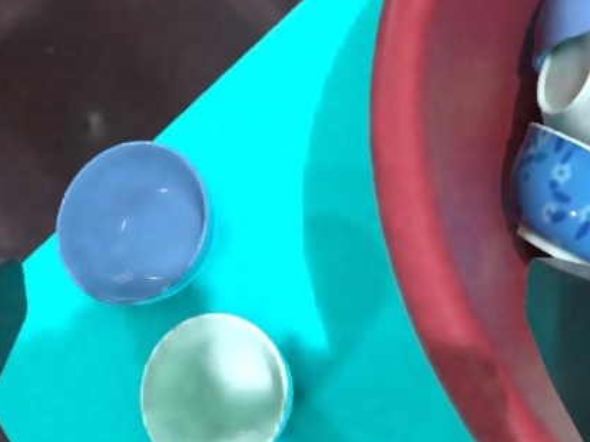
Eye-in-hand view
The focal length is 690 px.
The light blue bowl at x=589, y=5 — depth? [mm] Write numbers in words.
three hundred millimetres
I'd like to know which is nearer the camera: the spot at pixel x=73, y=53 or the spot at pixel x=461, y=33.
the spot at pixel x=461, y=33
How far away from the viewer does the spot at pixel x=481, y=138 sit? [mm] Write numbers in words.
three hundred twenty-two millimetres
How far into the scene is the spot at pixel x=168, y=26, counting from the camera? [mm] Write numbers in words.
one thousand three hundred three millimetres
What's the camera depth reading for the spot at pixel x=274, y=376? [mm] Write numbers in words.
three hundred eighty-seven millimetres
Depth check: is the spot at pixel x=148, y=278 in front of the spot at pixel x=35, y=113 from the camera's point of view? Return a boolean.
true
